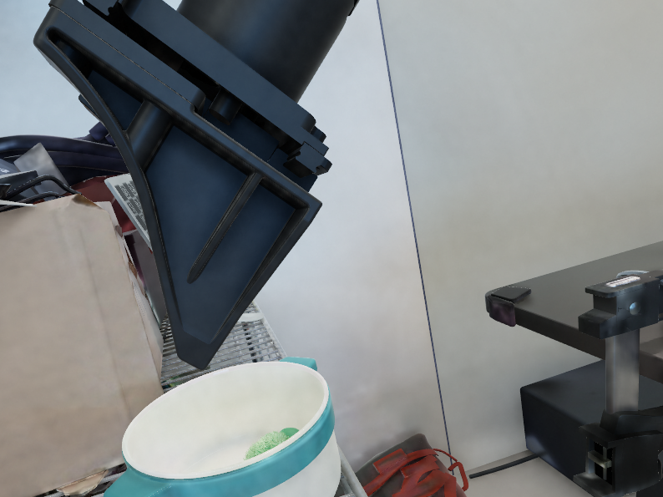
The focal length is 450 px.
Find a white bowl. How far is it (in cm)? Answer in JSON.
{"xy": [209, 494], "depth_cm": 21.3}
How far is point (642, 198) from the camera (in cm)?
114.6
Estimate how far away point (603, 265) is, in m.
0.414
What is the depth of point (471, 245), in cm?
109.7
